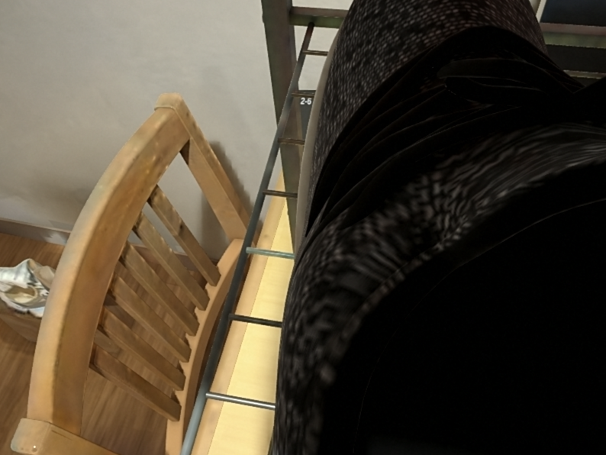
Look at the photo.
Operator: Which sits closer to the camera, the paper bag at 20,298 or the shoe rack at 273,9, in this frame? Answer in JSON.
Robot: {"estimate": "shoe rack"}
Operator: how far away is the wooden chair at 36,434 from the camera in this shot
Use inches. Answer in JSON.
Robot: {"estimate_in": 20.1}
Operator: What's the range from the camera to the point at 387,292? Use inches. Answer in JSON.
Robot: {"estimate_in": 3.6}
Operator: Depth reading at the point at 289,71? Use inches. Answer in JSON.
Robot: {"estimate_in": 13.8}
